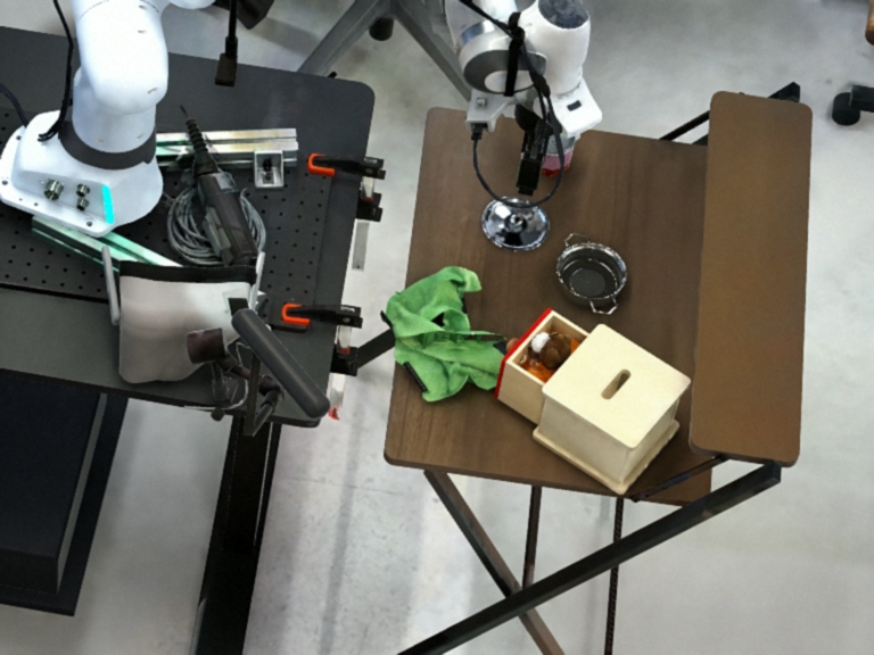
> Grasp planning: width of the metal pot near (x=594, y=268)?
0.10 meters.
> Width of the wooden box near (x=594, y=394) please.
0.26 meters.
